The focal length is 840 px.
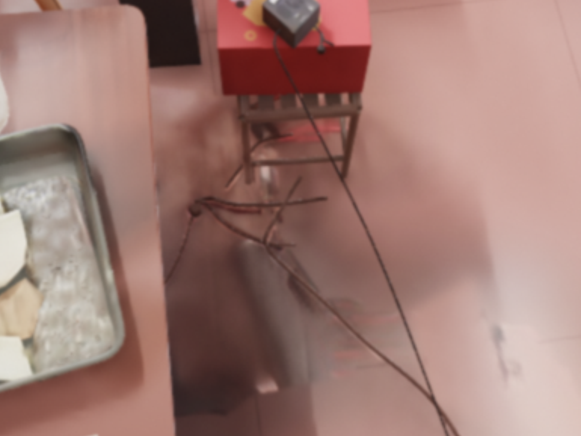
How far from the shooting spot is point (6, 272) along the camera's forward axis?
1.121m

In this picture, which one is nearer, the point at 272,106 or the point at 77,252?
the point at 77,252

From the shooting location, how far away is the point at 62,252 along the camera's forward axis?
45.27 inches

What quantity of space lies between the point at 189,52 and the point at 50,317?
2.819 ft

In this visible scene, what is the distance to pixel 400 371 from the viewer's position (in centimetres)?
161.1

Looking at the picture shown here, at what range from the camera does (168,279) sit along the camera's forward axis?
1675 mm

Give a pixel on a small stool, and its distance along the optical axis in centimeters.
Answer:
[282,113], 149.7 centimeters

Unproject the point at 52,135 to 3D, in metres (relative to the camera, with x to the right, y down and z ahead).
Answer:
(-0.336, -0.117, 1.189)

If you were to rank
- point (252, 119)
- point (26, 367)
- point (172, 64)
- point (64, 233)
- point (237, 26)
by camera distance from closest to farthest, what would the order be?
1. point (26, 367)
2. point (64, 233)
3. point (237, 26)
4. point (252, 119)
5. point (172, 64)

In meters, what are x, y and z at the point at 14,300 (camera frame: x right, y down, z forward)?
(-0.370, 0.111, 1.119)

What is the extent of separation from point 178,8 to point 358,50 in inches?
18.03

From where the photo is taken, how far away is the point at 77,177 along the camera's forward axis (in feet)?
3.932

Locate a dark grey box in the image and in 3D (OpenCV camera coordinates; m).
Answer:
[292,12], at (0.002, -0.324, 1.344)

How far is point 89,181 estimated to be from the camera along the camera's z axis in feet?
3.781

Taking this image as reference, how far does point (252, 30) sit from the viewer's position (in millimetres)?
1381

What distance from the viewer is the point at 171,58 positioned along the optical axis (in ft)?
6.005

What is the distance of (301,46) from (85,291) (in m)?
0.536

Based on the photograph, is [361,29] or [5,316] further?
[361,29]

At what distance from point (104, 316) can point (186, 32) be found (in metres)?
0.811
